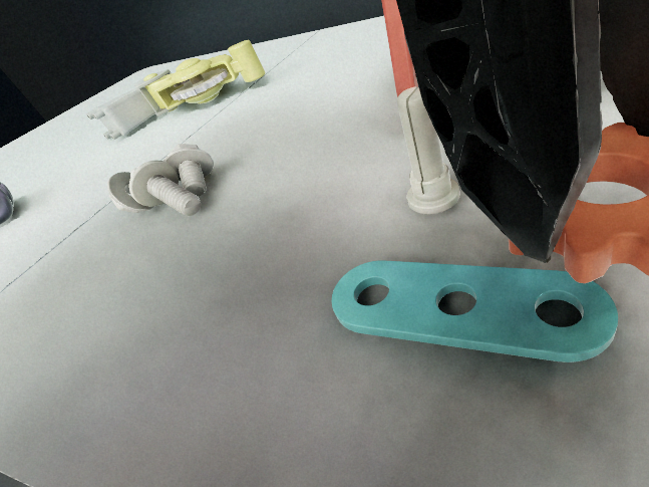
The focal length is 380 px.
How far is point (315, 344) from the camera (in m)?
0.15
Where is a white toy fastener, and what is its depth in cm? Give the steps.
Position in the image: (425, 143)
Edge pixels: (398, 108), (440, 212)
Size in pixels = √((440 - 398)² + (212 - 108)²) = 112 px
True size ≈ 5.4 cm
Distance from the camera = focal length × true size / size in pixels = 380 × 5.4 / 112 = 18.3 cm
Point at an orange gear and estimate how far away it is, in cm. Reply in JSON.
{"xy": [624, 232], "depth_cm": 7.8}
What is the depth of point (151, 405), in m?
0.15
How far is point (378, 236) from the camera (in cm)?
19.3
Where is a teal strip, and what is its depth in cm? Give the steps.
Position in the image: (496, 291)
Edge pixels: (336, 284), (617, 324)
Size in pixels = √((617 - 336)² + (324 - 284)²) = 284 px
True size ≈ 10.4 cm
Distance from the camera = focal length × true size / size in pixels = 380 × 10.4 / 284 = 13.9 cm
